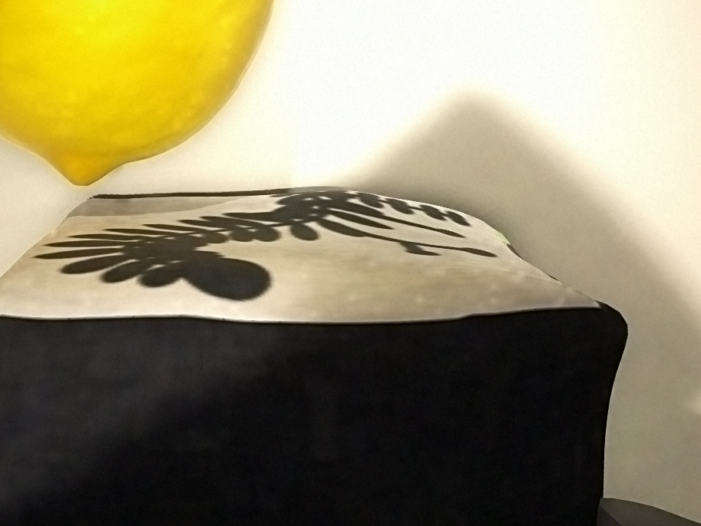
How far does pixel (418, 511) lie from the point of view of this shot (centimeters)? ~12.7 centimeters
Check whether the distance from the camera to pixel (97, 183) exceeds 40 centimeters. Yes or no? No
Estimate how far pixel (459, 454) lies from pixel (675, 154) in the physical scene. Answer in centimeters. ~9.5 centimeters
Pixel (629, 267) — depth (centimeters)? ~20.4 centimeters
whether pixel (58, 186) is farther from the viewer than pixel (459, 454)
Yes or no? Yes
